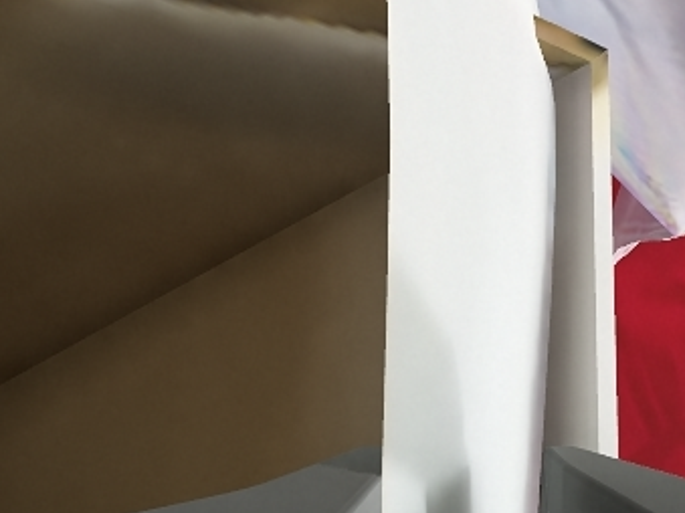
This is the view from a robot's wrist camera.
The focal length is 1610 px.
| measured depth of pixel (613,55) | 32.2 centimetres |
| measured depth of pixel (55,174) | 18.8 centimetres |
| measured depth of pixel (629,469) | 10.2 centimetres |
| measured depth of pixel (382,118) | 17.4 centimetres |
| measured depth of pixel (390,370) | 10.4 centimetres |
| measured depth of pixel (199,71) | 16.5 centimetres |
